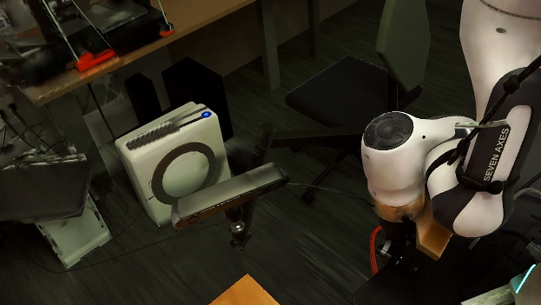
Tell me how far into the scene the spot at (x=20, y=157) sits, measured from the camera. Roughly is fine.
2.0 m.
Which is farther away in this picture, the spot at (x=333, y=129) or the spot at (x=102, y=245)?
The spot at (x=102, y=245).
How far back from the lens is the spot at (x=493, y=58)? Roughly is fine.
0.5 m.
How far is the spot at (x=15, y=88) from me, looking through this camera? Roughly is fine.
2.1 m.
